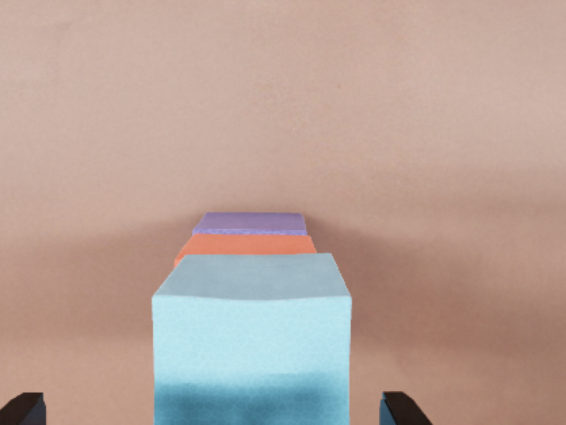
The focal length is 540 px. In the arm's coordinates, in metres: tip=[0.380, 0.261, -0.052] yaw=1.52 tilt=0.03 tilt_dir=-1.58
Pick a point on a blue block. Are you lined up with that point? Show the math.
Blue block: pixel (271, 399)
Spot straight below the gripper: (219, 394)
Error right in the picture ≈ 0.016 m
Error up in the picture ≈ -0.001 m
Picture right, in the arm's axes = (cos(yaw), sin(yaw)) = (cos(1.52), sin(1.52)) = (0.051, 0.999)
Picture up, in the arm's axes = (-sin(yaw), cos(yaw)) = (-0.999, 0.051)
Move = error right × picture right + error up × picture up = 0.016 × (0.051, 0.999) + (-0.001) × (-0.999, 0.051) = (0.002, 0.016) m
New position = tip + move = (0.380, 0.261) + (0.002, 0.016) = (0.382, 0.277) m
Length of the move = √(0.002² + 0.016²) = 0.016 m
Lined up (within 0.02 m)? 0.016 < 0.02, so yes
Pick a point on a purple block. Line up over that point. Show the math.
Purple block: pixel (222, 222)
Spot straight below the gripper: (219, 394)
Error right in the picture ≈ -0.012 m
Error up in the picture ≈ 0.029 m
Picture right, in the arm's axes = (cos(yaw), sin(yaw)) = (cos(1.52), sin(1.52)) = (0.051, 0.999)
Picture up, in the arm's axes = (-sin(yaw), cos(yaw)) = (-0.999, 0.051)
Move = error right × picture right + error up × picture up = -0.012 × (0.051, 0.999) + 0.029 × (-0.999, 0.051) = (-0.030, -0.011) m
New position = tip + move = (0.380, 0.261) + (-0.030, -0.011) = (0.350, 0.250) m
Length of the move = √((-0.030)² + (-0.011)²) = 0.032 m
Lined up before moving (within 0.02 m)? 0.032 ≥ 0.02, so no
